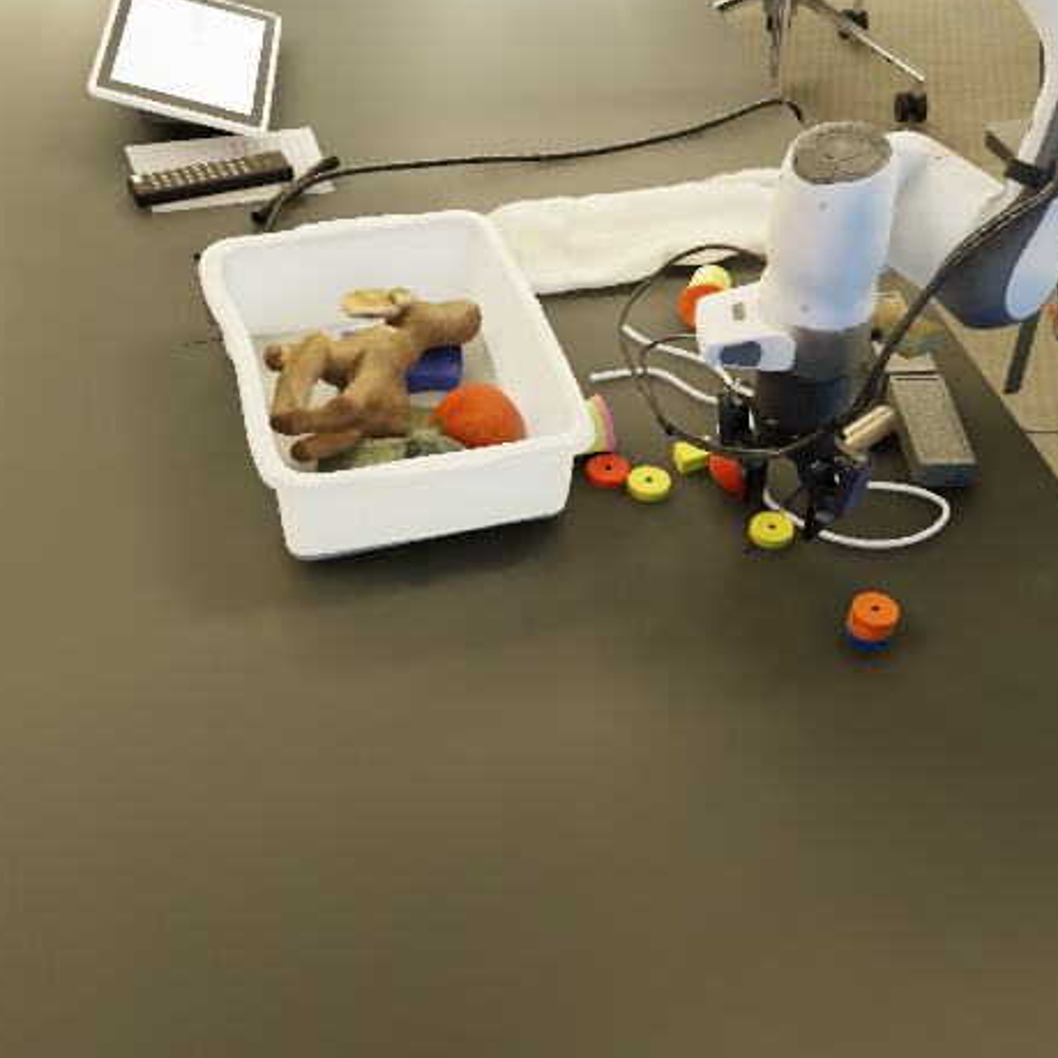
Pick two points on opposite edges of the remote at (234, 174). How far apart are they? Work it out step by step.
Physical size ≈ 16.6 cm
Opposite edges: (129, 193), (292, 164)
Size in pixels = √((292 - 129)² + (193 - 164)²) = 166 px
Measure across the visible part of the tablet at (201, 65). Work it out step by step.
Physical size ≈ 18.0 cm
Opposite edges: (103, 39), (271, 85)
Size in pixels = √((271 - 103)² + (85 - 39)²) = 174 px
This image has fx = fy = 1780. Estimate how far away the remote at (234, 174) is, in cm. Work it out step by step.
Distance from the camera = focal length × physical size / size in pixels = 1780 × 16.6 / 166 = 178.0 cm
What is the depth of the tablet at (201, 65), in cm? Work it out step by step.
Distance from the camera = focal length × physical size / size in pixels = 1780 × 18.0 / 174 = 184.1 cm
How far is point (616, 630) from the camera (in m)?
1.39
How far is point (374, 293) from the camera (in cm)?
157.5
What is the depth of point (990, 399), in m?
1.65
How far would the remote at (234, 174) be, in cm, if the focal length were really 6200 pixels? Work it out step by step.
Distance from the camera = focal length × physical size / size in pixels = 6200 × 16.6 / 166 = 620.0 cm
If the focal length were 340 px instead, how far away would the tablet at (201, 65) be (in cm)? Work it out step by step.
Distance from the camera = focal length × physical size / size in pixels = 340 × 18.0 / 174 = 35.2 cm
